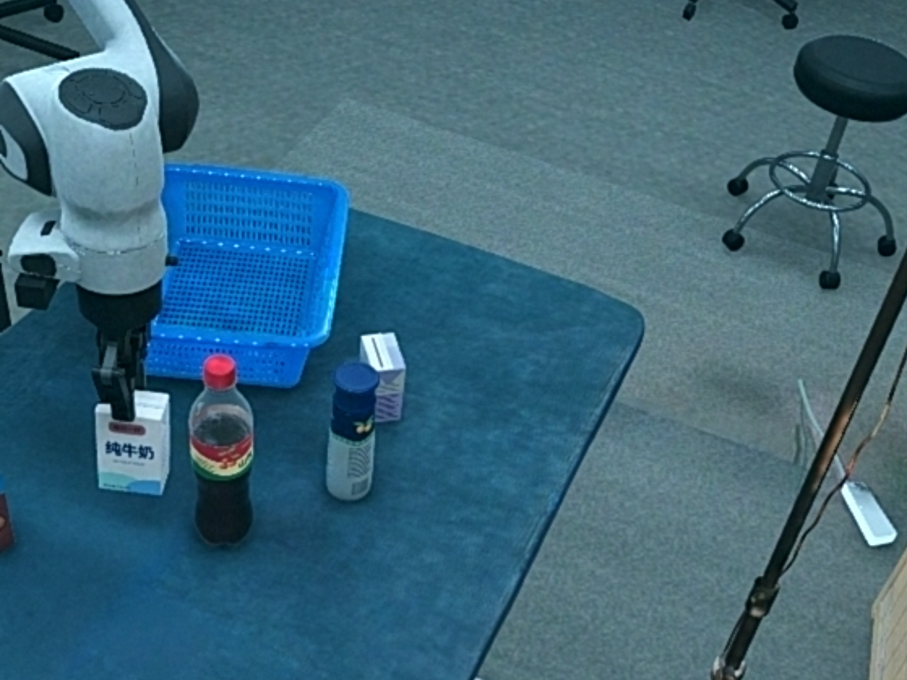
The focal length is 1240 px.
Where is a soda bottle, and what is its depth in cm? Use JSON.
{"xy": [224, 442], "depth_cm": 121.9}
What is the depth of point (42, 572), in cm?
127.8
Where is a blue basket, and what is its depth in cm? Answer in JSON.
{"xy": [326, 262], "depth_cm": 155.2}
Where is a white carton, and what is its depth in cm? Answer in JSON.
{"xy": [130, 455], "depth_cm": 125.0}
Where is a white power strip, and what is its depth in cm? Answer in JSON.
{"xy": [867, 520], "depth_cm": 258.7}
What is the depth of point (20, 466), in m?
1.376
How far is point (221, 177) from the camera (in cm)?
165.9
